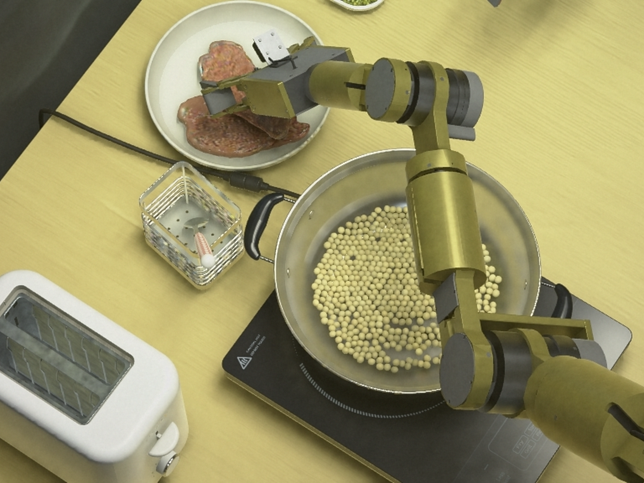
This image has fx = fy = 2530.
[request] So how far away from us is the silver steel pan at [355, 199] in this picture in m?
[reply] 2.70 metres
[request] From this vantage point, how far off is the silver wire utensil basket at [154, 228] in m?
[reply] 2.76 metres
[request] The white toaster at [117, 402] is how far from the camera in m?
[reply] 2.51 metres
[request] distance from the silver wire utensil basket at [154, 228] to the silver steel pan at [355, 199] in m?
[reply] 0.23 metres
